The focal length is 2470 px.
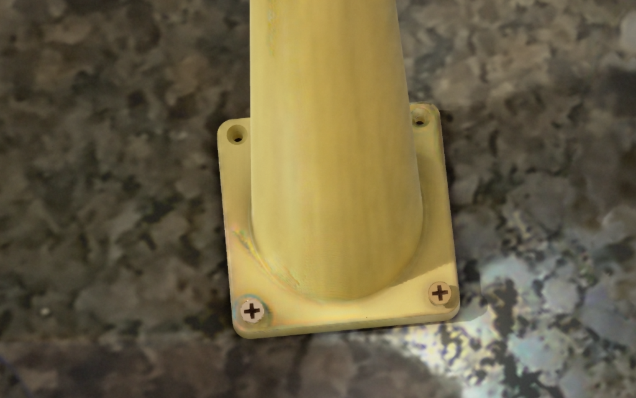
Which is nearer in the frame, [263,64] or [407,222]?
[263,64]

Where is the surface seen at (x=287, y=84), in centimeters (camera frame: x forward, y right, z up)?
(59.2, -0.7, 2.7)

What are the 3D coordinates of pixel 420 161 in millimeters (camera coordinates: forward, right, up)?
(683, 28, 10)

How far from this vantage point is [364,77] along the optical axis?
59.1 centimetres

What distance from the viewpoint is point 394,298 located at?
673 millimetres

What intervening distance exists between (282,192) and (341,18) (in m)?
0.079

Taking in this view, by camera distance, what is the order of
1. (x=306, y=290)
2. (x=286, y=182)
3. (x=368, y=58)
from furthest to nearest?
(x=306, y=290), (x=286, y=182), (x=368, y=58)

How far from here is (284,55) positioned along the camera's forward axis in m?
0.583

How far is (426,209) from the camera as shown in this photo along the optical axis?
67.9 centimetres

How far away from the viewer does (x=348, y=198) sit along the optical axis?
2.069 feet

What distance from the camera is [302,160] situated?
0.618 meters

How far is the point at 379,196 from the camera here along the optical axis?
25.03 inches

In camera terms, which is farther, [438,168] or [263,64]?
[438,168]

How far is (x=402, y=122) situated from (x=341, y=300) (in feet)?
0.228

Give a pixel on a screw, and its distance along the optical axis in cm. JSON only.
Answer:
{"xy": [436, 297], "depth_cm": 66.8}

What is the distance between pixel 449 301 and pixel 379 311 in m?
0.019

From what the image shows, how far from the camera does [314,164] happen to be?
2.025 feet
